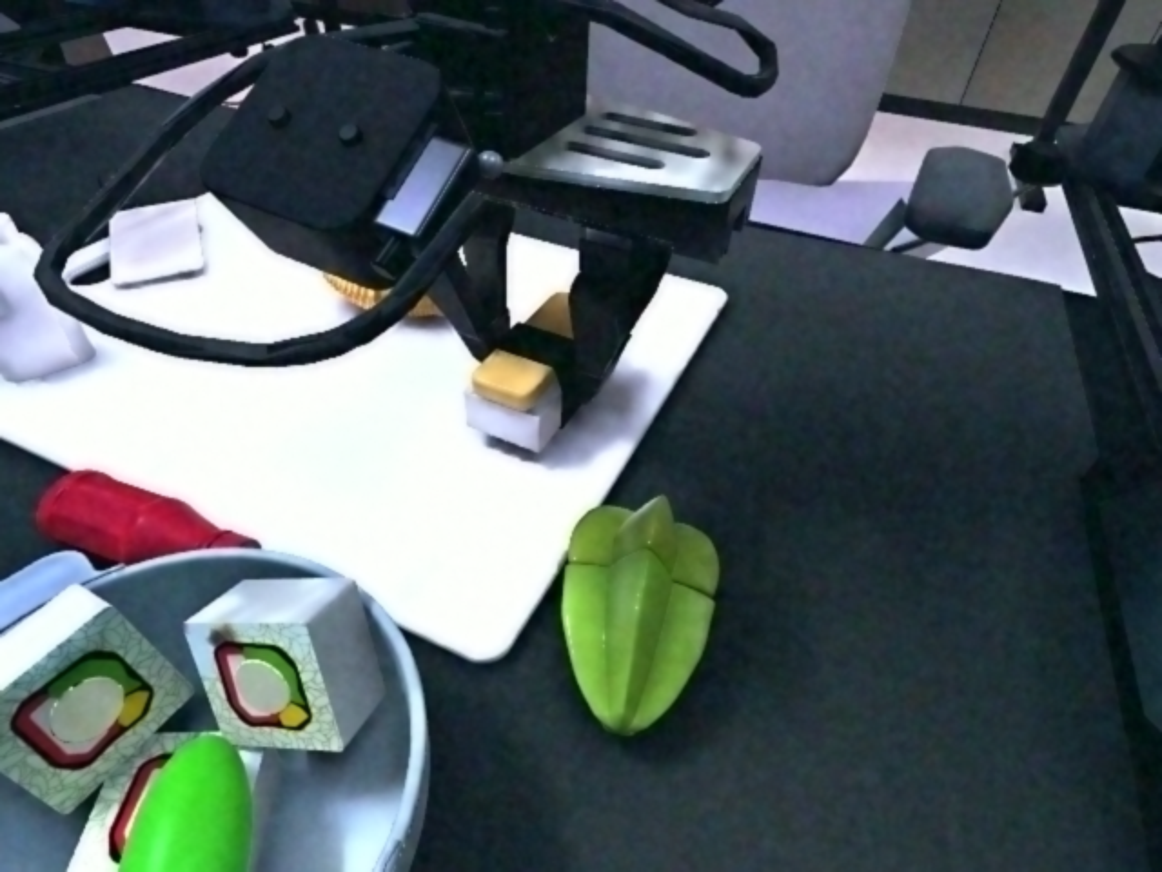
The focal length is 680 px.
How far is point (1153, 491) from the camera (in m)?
0.248
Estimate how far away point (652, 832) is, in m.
0.195
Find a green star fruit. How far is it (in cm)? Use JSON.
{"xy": [645, 638], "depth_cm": 20.1}
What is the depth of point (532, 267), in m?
0.417
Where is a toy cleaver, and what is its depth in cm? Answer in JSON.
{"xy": [173, 251], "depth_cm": 40.2}
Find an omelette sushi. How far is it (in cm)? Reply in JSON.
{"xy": [512, 384], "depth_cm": 26.8}
